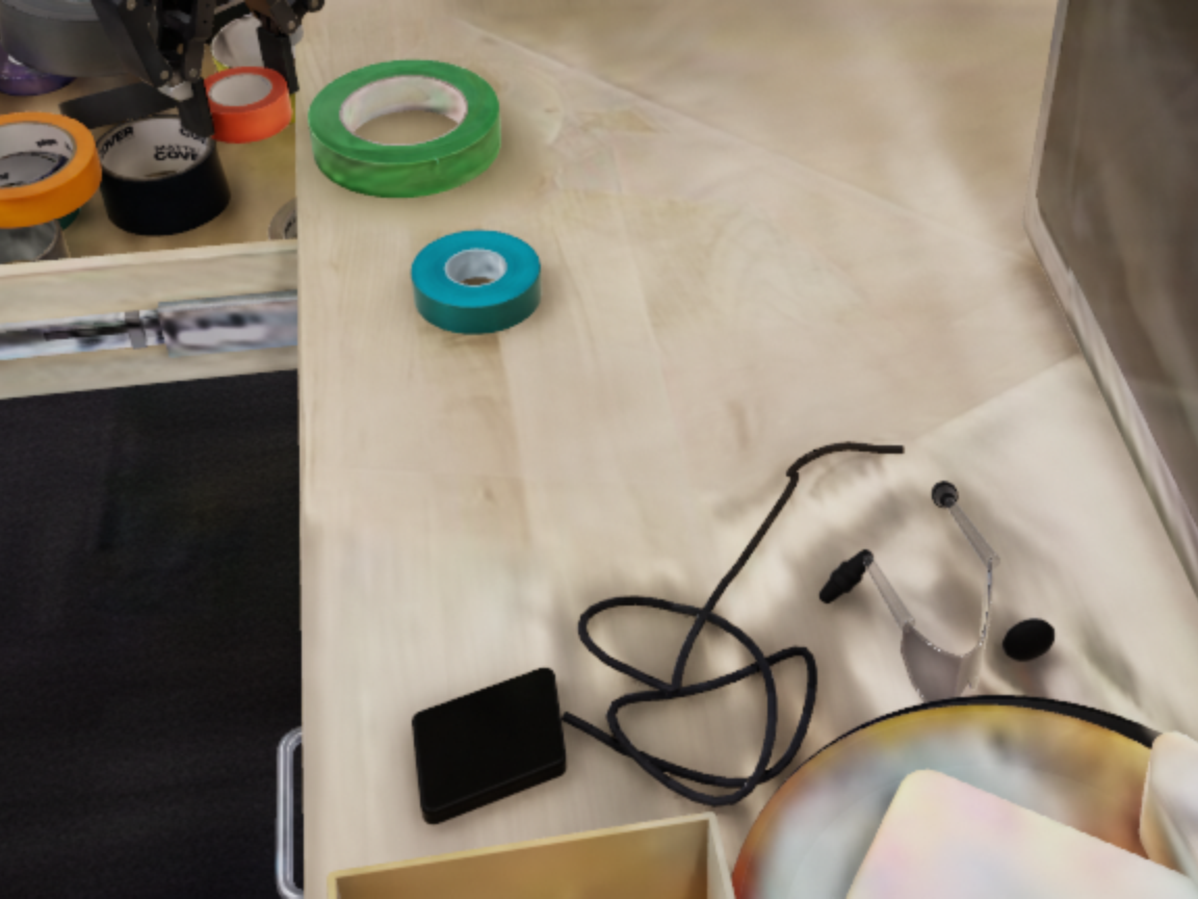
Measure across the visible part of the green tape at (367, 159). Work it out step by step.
Real span ≈ 11.5 cm
Edges: (310, 129), (501, 129)
Span in the image = 501 - 310 = 191 px
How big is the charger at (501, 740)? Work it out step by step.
Real span ≈ 6.6 cm
Edges: (416, 772), (561, 719)
Span in the image = sqrt((561 - 416)^2 + (772 - 719)^2) = 154 px
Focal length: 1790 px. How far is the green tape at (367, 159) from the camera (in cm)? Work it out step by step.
Distance from the camera = focal length * real span / span in the image = 1790 * 11.5 / 191 = 107.8 cm
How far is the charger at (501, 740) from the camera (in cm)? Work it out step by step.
Distance from the camera = focal length * real span / span in the image = 1790 * 6.6 / 154 = 76.7 cm
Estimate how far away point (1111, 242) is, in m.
0.903
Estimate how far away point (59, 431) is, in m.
2.203
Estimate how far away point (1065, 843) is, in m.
0.706
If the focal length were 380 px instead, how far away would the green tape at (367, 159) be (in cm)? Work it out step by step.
Distance from the camera = focal length * real span / span in the image = 380 * 11.5 / 191 = 22.9 cm
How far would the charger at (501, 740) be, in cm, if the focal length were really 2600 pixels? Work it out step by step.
Distance from the camera = focal length * real span / span in the image = 2600 * 6.6 / 154 = 111.4 cm
